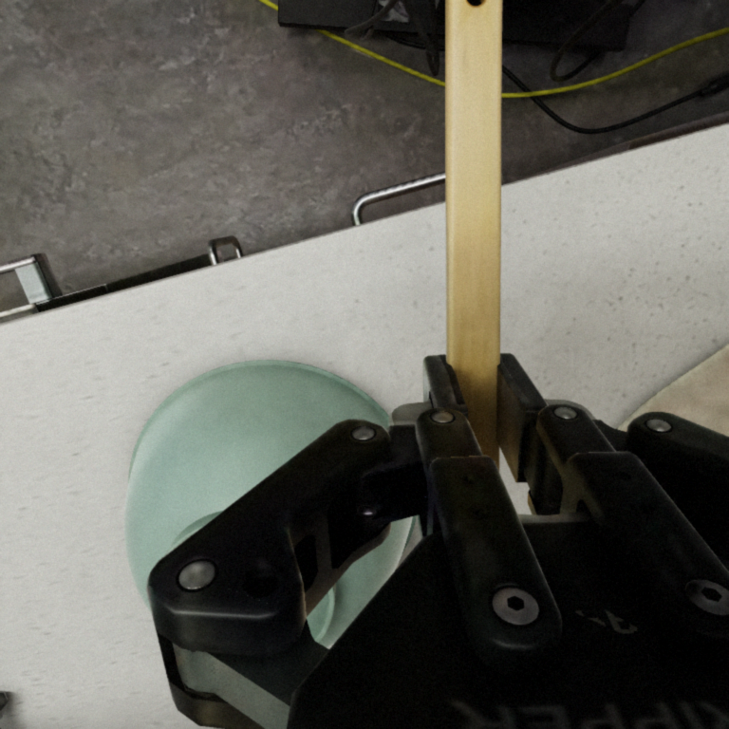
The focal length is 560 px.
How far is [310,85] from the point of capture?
1055 mm

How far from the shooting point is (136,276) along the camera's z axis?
2.048 feet

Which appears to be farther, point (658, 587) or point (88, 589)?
point (88, 589)

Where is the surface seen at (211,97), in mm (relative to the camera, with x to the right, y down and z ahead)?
(-291, -508, 1059)

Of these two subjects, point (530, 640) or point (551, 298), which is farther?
point (551, 298)

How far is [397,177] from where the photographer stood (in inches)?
43.32

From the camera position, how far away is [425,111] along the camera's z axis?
42.07 inches

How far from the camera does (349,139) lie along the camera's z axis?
108.1 centimetres

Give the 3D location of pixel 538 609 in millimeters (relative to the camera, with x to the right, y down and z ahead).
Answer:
(22, 31, 71)

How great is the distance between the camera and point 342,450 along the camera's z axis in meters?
0.115

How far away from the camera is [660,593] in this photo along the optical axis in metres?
0.074

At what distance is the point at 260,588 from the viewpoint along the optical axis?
86 mm

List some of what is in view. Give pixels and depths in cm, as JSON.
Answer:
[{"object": "drawer handle", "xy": [412, 187], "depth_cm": 38.4}]

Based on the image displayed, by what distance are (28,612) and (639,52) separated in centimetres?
124.7

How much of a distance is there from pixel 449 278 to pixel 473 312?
0.012 m

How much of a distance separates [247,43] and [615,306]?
39.14 inches
